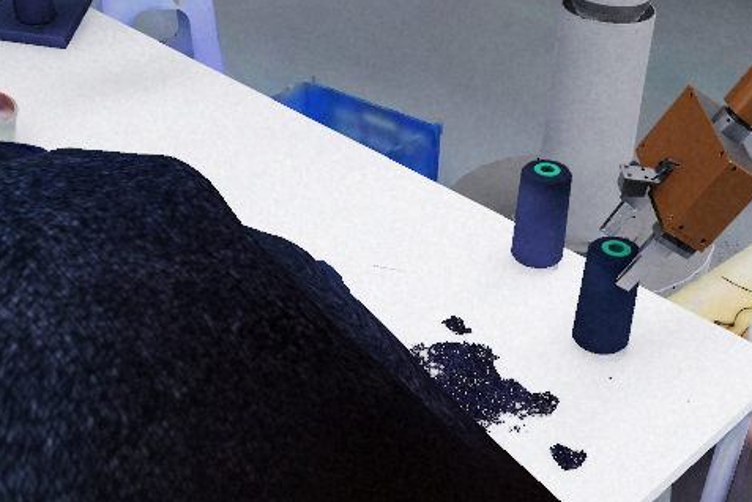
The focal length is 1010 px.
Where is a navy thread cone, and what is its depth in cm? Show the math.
Position in the image: (547, 220)
Endpoints: (535, 268), (548, 159)
Size in the image = sqrt((548 - 535)^2 + (268 - 159)^2) = 110 px
Real size: about 12.3 cm
Depth = focal length * real size / size in the image = 1010 * 12.3 / 110 = 112.9 cm
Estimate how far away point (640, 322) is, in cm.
110.7
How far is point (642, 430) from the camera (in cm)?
97.1
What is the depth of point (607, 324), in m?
1.023
